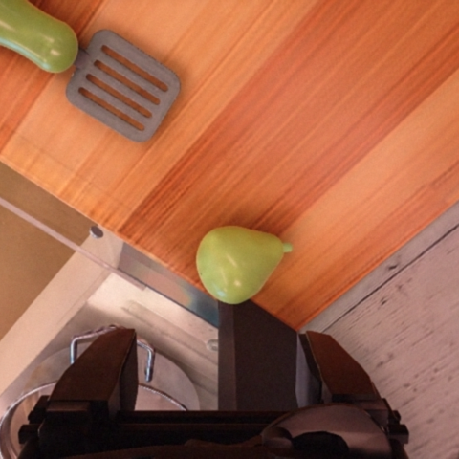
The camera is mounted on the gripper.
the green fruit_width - 33mm
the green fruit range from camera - 221mm
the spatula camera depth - 189mm
